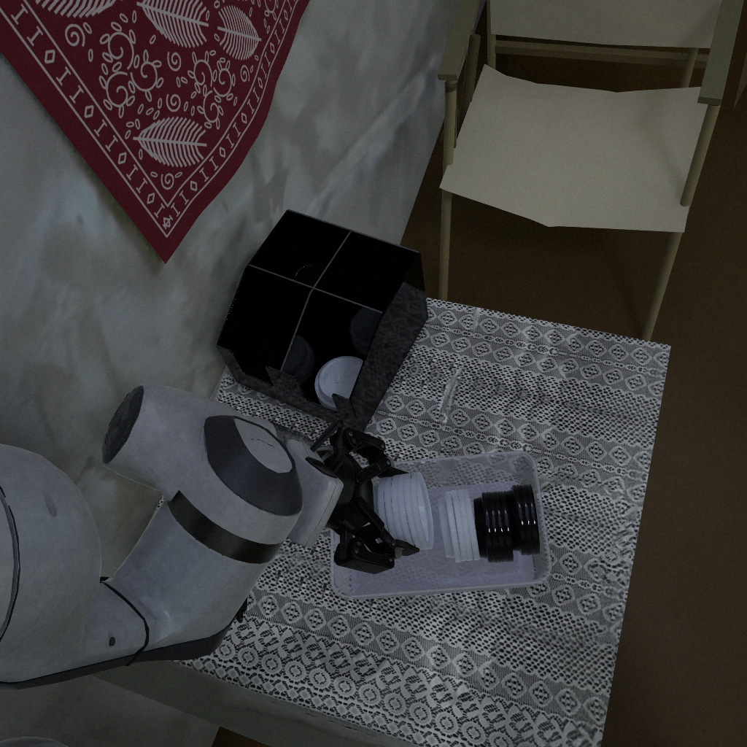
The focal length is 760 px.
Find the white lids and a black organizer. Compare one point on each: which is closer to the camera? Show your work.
White lids: at (456, 524), depth ≈ 85.8 cm
Black organizer: at (281, 349), depth ≈ 110.6 cm
Compare the depths: 85.8 < 110.6
Answer: white lids
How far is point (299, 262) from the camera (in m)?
1.128
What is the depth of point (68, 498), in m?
0.376
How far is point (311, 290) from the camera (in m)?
0.973
